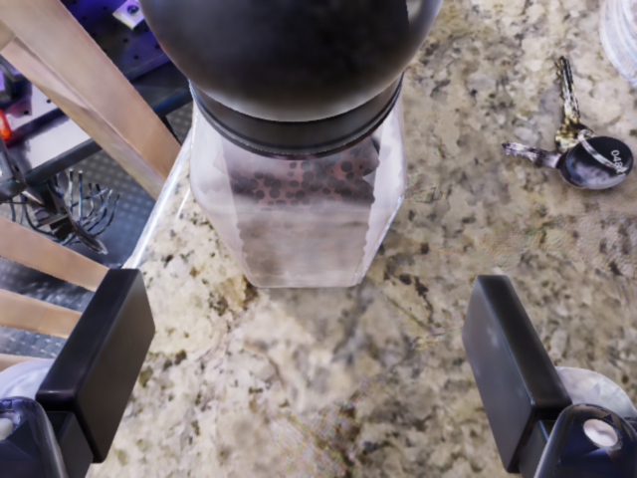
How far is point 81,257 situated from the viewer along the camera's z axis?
1.232 feet

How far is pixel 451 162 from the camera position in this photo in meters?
0.244

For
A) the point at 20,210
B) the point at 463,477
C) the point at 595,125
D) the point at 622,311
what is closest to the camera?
the point at 463,477

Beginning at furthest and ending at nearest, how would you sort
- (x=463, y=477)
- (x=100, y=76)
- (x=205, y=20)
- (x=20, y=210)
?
(x=20, y=210), (x=100, y=76), (x=463, y=477), (x=205, y=20)

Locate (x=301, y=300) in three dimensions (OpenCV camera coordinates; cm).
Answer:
(-0.8, 2.9, 22.3)

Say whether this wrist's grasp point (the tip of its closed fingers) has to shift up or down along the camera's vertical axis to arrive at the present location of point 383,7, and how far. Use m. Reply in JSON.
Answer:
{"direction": "up", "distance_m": 0.041}

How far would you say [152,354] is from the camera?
8.49 inches

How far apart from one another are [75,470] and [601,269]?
0.764 ft

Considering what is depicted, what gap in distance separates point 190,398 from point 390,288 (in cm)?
10.4

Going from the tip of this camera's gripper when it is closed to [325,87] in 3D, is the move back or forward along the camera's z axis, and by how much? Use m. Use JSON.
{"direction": "back", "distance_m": 0.053}

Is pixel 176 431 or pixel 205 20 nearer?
pixel 205 20

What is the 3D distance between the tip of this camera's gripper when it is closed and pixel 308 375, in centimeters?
10.3

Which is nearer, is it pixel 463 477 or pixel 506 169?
pixel 463 477

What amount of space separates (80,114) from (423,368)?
26.1cm

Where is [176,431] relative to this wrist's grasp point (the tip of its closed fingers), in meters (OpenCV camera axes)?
(-0.059, 0.075, 0.082)

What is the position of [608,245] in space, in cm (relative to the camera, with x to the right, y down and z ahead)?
(14.2, 0.3, 23.2)

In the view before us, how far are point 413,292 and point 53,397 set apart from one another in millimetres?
170

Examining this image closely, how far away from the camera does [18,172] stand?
0.452 metres

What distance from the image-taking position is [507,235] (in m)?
0.233

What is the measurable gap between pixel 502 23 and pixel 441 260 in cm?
14.5

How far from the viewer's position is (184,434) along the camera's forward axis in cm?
20.6

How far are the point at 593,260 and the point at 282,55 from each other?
0.218 metres

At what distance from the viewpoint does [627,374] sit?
0.215m

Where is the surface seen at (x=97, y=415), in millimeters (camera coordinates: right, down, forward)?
(-42, 33, 89)

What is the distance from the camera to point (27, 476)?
0.065 meters

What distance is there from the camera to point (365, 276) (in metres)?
0.227
